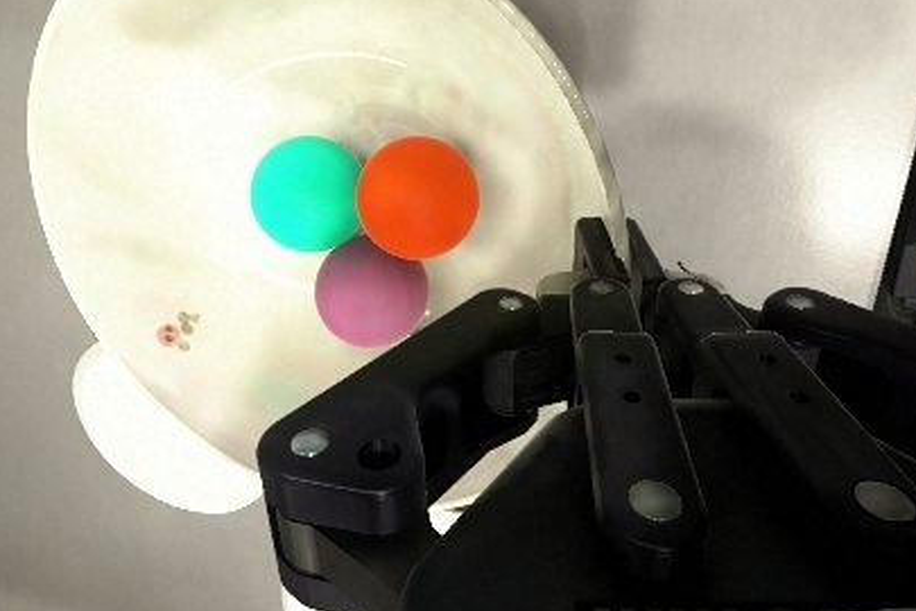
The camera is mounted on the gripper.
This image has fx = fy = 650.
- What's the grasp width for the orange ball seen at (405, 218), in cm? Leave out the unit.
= 3.8
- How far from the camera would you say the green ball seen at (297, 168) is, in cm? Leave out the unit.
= 20.2
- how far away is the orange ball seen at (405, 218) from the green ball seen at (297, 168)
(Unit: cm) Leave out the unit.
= 4.0
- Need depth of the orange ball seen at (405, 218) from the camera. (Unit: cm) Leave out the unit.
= 19.0
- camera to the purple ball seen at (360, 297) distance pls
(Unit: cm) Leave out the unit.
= 20.6
